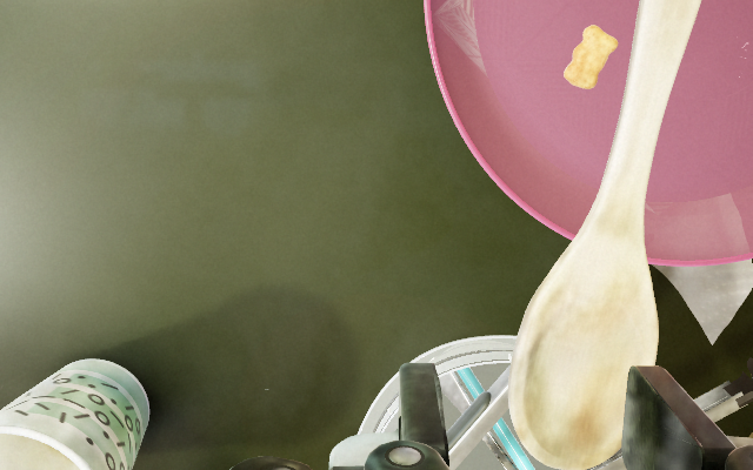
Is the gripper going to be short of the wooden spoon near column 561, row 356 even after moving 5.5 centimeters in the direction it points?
Yes
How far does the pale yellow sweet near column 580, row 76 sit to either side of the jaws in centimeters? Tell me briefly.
Maybe 4.0 centimeters right.
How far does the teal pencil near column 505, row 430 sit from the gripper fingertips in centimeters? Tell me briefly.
About 26.2 centimeters from the teal pencil near column 505, row 430.
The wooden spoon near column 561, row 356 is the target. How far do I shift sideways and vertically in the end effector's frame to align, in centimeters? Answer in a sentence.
The gripper should go 3.4 centimeters right and 3.2 centimeters down.
